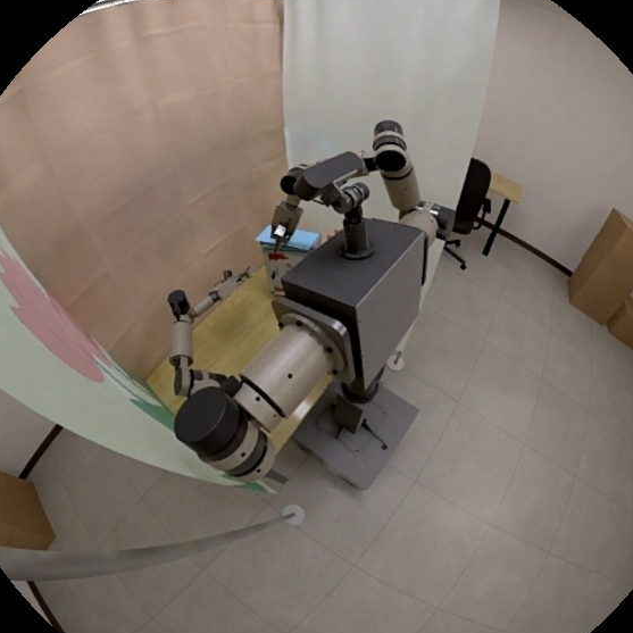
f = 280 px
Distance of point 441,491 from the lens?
125 cm
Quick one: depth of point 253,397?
42 cm
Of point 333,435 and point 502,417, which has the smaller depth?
point 333,435
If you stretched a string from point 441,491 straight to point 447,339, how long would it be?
109 cm
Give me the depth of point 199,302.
85 cm
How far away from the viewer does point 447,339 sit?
190 cm
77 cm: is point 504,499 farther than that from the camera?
yep
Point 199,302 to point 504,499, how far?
195 cm
